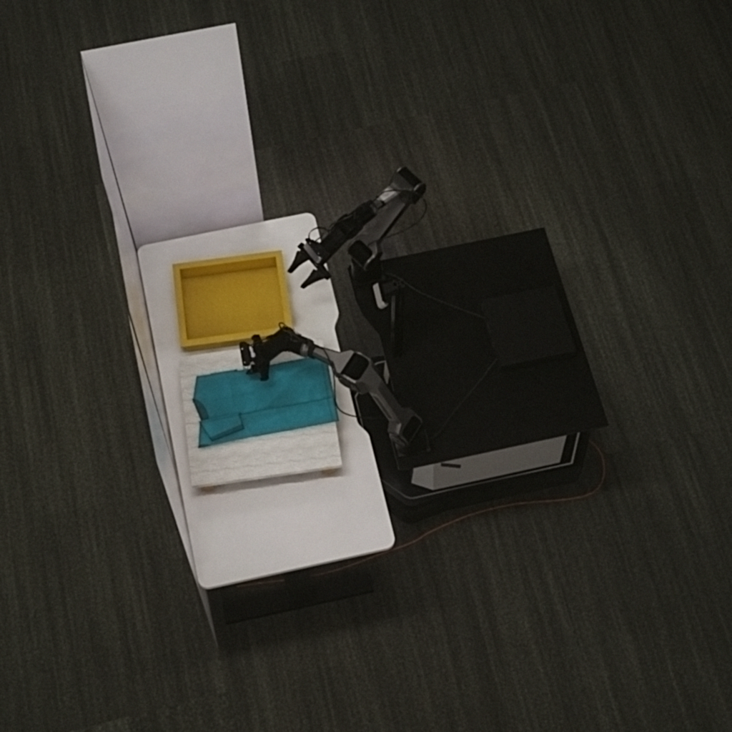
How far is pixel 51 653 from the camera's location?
197.93 inches

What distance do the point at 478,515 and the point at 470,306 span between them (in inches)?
34.66

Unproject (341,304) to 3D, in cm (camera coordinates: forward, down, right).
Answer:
(560.3, -23.5, -9.4)

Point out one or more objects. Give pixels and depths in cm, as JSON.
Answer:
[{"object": "tub", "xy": [250, 287], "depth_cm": 477.7}, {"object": "board", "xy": [225, 462], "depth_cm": 440.6}]

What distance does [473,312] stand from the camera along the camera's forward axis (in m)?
4.726

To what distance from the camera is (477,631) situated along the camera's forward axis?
198.89 inches

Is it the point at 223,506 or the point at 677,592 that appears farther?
the point at 677,592

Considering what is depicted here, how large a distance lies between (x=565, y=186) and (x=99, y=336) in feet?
6.255

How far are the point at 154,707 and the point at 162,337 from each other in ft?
4.139

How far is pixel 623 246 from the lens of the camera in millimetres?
5706

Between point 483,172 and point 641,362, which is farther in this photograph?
point 483,172

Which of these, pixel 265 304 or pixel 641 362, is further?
pixel 641 362

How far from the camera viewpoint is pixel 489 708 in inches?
194.39

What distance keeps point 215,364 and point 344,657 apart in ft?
3.830

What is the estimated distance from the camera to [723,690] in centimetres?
496.0

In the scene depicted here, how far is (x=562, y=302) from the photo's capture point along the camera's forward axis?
4740 mm

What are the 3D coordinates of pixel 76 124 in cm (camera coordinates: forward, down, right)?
(596.6, -97.6, -117.3)

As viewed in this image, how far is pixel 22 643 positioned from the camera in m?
5.042
